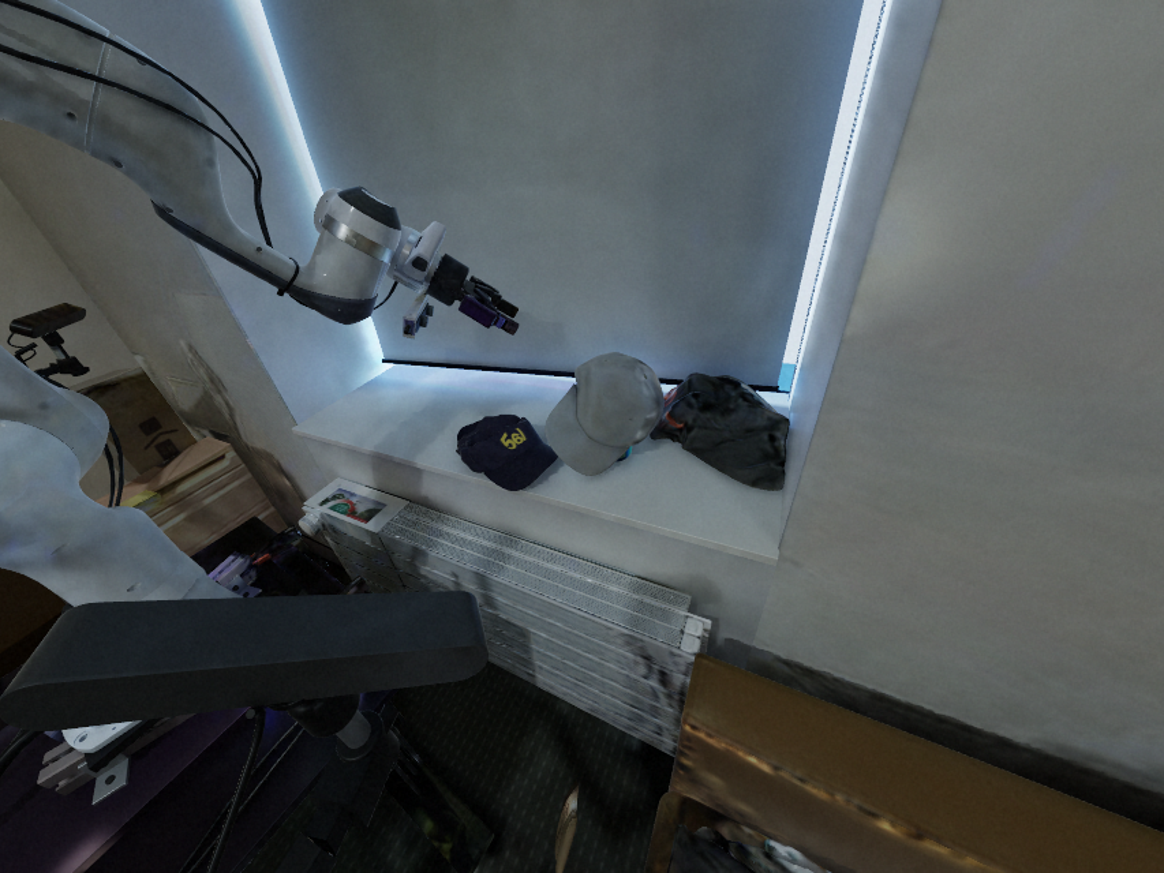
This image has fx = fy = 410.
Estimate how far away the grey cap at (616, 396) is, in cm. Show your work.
Physical span ≈ 23.9 cm
Opposite edges: (558, 456), (648, 365)
Apparent span = √((648 − 558)² + (456 − 365)²) = 128 px
Depth = focal length × physical span / apparent span = 410 × 23.9 / 128 = 76.6 cm
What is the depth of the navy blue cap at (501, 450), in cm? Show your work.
Physical span ≈ 15.5 cm
Opposite edges: (479, 473), (530, 422)
Apparent span = √((530 − 479)² + (473 − 422)²) = 72 px
Depth = focal length × physical span / apparent span = 410 × 15.5 / 72 = 88.3 cm
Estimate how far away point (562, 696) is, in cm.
103.3
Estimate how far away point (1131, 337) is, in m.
0.34
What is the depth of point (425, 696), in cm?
126.9
